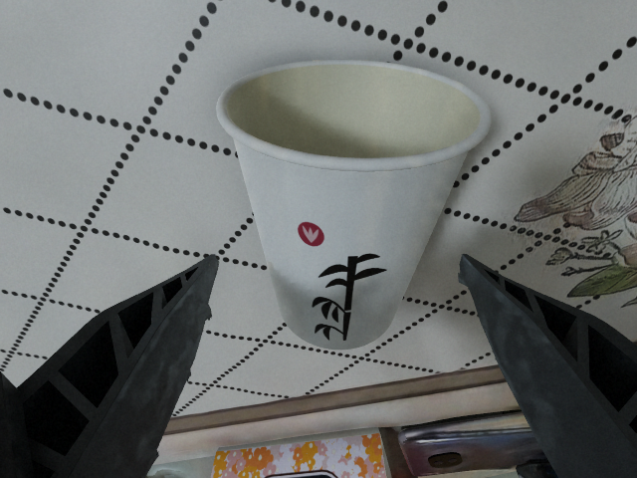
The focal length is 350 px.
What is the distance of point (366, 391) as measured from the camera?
246 millimetres

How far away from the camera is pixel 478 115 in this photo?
0.092 m

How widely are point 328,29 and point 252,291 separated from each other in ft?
0.427

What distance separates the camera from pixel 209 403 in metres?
0.256

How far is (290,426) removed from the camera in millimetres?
271

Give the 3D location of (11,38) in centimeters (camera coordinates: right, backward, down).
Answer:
(-10.7, -12.1, -7.0)

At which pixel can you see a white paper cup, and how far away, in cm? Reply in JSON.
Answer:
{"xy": [345, 133], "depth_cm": 13.8}

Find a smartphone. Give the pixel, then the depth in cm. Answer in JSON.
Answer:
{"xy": [464, 454], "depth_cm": 27.4}

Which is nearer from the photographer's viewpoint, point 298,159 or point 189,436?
point 298,159

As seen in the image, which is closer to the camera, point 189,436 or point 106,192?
point 106,192

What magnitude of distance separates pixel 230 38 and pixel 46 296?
0.174 meters

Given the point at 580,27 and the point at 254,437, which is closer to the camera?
the point at 580,27

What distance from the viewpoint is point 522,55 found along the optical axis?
0.123m

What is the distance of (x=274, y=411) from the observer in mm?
261

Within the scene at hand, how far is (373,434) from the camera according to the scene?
0.868 feet

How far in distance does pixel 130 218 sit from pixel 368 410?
210mm

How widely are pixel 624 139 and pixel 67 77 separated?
0.219 metres

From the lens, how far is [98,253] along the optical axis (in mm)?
176

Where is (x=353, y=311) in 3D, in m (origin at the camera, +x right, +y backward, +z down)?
(0.012, -0.115, 0.024)
